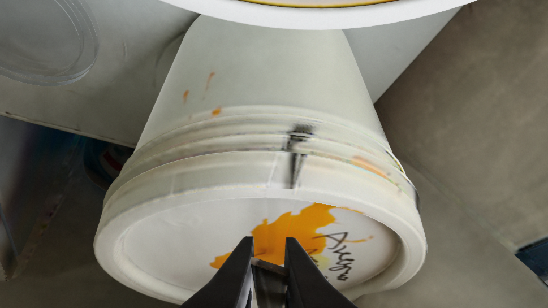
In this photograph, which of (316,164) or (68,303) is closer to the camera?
(316,164)

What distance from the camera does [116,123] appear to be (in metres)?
0.402

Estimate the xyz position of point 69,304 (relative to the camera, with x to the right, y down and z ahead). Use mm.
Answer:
(-489, 360, 853)

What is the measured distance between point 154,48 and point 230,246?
204 mm

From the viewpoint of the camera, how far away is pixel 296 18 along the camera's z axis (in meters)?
0.094

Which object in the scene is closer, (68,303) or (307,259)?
(307,259)

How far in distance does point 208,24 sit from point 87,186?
0.934 m

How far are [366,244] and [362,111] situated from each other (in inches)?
3.16

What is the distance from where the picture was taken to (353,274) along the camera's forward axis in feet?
0.833

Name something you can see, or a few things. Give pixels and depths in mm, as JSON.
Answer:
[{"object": "clear plastic lid", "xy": [82, 0], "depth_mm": 285}]

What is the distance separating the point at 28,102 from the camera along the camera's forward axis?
37.7 centimetres

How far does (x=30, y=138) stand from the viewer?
27.58 inches

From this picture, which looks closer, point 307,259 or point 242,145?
point 307,259

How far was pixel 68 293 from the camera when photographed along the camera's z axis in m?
0.865

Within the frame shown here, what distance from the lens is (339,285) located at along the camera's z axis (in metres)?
0.273

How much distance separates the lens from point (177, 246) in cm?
21.7

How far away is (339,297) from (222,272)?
27 millimetres

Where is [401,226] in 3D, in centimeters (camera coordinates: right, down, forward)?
(6.3, 3.6, 17.6)
